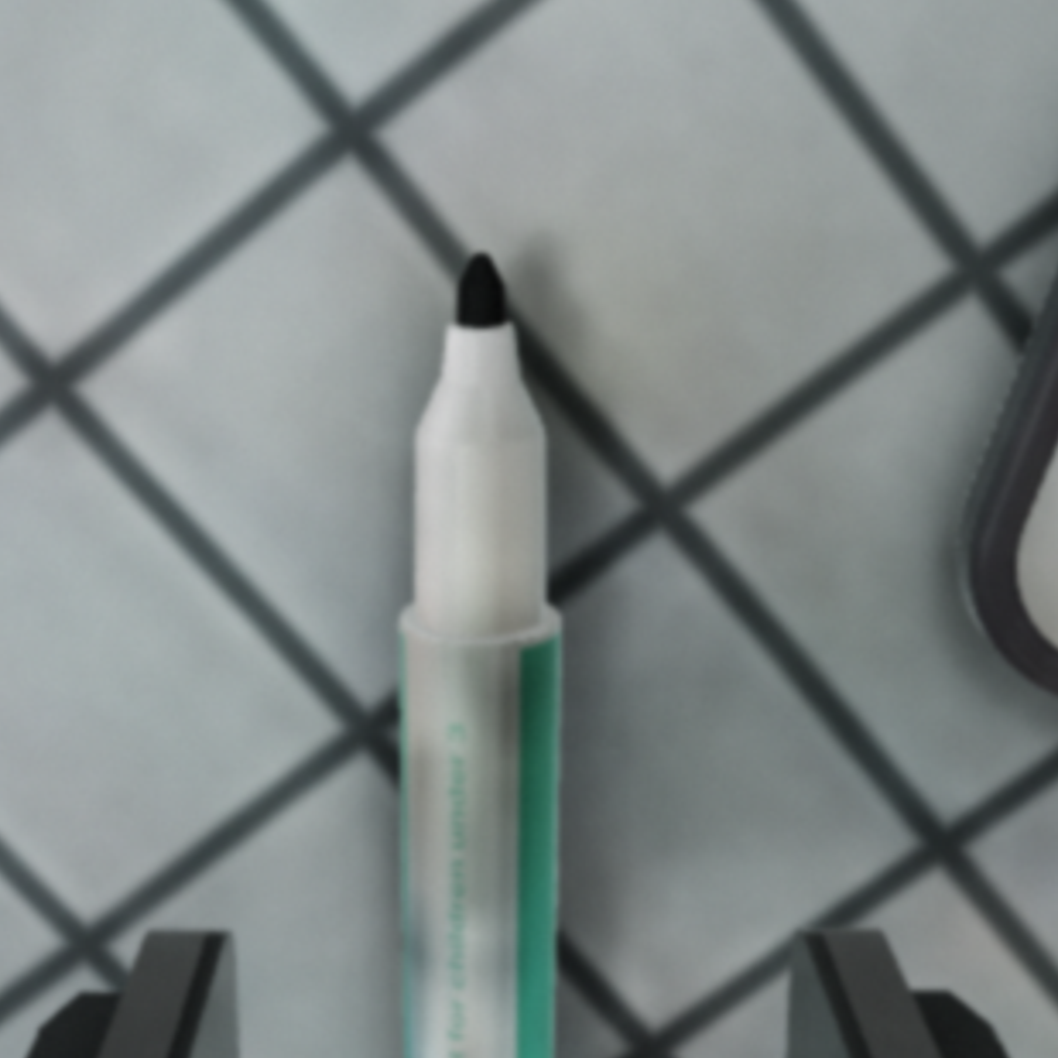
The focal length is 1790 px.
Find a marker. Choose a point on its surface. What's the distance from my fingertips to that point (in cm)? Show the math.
Where the fingertips would meet: at (514, 1055), depth ≈ 14.8 cm
Marker: at (484, 659), depth ≈ 16.3 cm
Forward = object depth - fingertip depth = 16.3 - 14.8 = 1.5 cm
Right of the fingertips ≈ -0.2 cm
Down from the fingertips ≈ -3.1 cm
Straight-line distance = sqrt(forward^2 + right^2 + down^2) = sqrt(1.5^2 + (-0.2)^2 + (-3.1)^2) = 3.4 cm
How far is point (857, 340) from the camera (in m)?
0.172
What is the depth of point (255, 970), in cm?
18.7
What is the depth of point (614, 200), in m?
0.169
